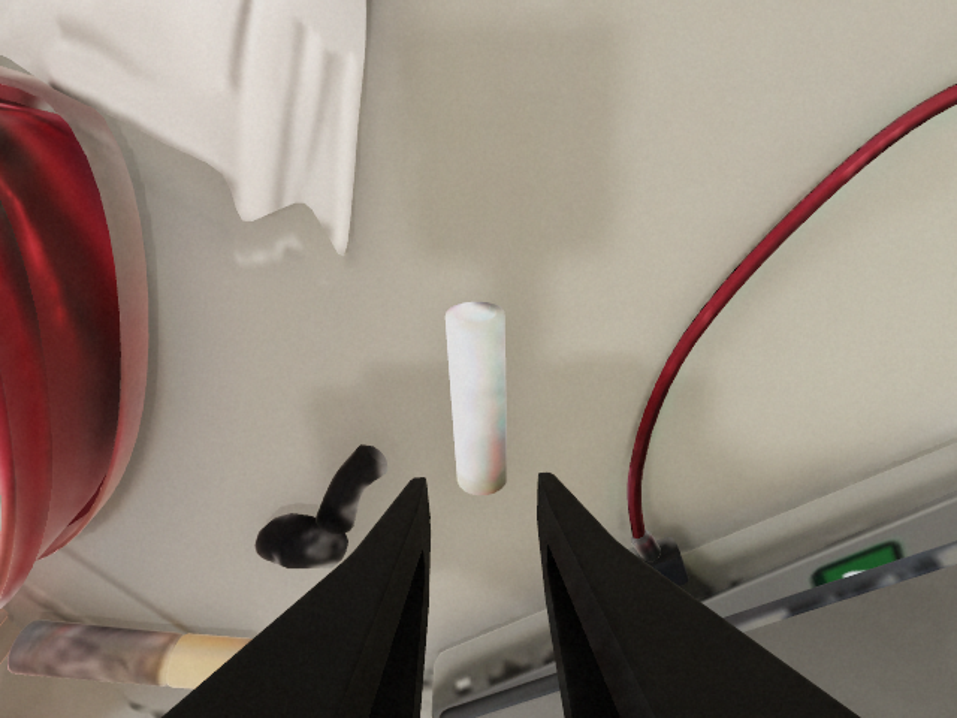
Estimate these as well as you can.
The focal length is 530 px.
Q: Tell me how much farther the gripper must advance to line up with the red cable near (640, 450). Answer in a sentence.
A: In the gripper's forward direction, the gap from the tips to the red cable near (640, 450) measures 2.8 cm.
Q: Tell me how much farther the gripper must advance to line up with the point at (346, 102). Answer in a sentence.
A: In the gripper's forward direction, the gap from the tips to the point at (346, 102) measures 3.0 cm.
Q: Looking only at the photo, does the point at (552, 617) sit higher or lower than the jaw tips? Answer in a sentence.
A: The point at (552, 617) is lower in the photo.
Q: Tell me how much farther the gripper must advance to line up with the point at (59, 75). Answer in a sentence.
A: In the gripper's forward direction, the gap from the tips to the point at (59, 75) measures 2.0 cm.
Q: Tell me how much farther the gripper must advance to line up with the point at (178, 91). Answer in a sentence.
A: In the gripper's forward direction, the gap from the tips to the point at (178, 91) measures 2.1 cm.
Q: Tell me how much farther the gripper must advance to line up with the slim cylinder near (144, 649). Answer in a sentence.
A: In the gripper's forward direction, the gap from the tips to the slim cylinder near (144, 649) measures 2.2 cm.
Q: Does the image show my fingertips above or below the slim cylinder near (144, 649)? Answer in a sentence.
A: The fingertips appear above the slim cylinder near (144, 649) in the image.
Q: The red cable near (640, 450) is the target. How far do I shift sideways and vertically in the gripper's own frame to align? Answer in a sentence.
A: To center the red cable near (640, 450) on the tool axis, the gripper moves 4.4 cm right and 1.0 cm down.
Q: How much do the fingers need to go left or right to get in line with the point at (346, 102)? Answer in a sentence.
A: The side-to-side move that centers the gripper on the point at (346, 102) is 2.6 cm left.
